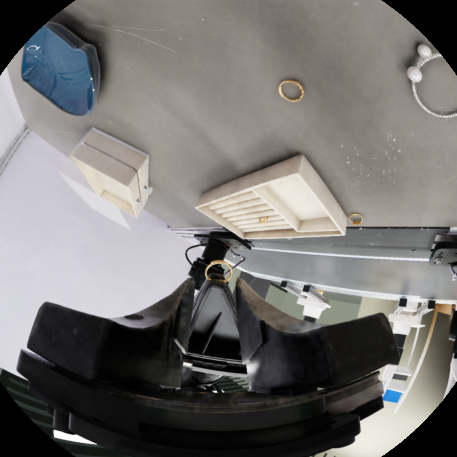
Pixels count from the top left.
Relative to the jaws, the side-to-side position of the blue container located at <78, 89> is 20.2 cm to the left.
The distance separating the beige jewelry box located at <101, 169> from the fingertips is 26.2 cm.
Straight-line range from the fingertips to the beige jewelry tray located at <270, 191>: 16.2 cm.
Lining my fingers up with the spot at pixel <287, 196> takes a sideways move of 9.4 cm to the right.
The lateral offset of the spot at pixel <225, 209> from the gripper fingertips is 0.7 cm to the right.
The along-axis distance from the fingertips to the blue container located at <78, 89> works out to 17.6 cm.
